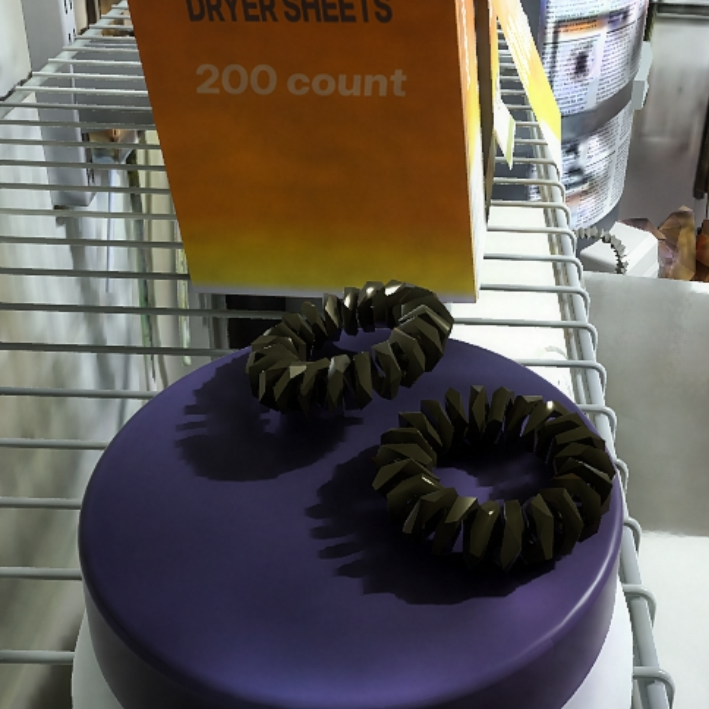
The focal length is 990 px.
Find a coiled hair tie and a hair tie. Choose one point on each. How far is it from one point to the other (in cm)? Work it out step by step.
Coiled hair tie: pixel (286, 365), depth ≈ 17.1 cm
Hair tie: pixel (424, 427), depth ≈ 16.2 cm
Difference in the image plane ≈ 2.6 cm
Depth difference = 17.1 − 16.2 = 0.9 cm
Total distance = √(difference in the image plane² + depth difference²) = √(2.6² + 0.9²) = 2.8 cm
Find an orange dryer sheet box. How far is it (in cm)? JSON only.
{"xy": [333, 3], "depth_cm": 30.6}
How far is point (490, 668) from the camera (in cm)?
13.3
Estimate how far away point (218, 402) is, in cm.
18.1
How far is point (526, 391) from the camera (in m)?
0.187
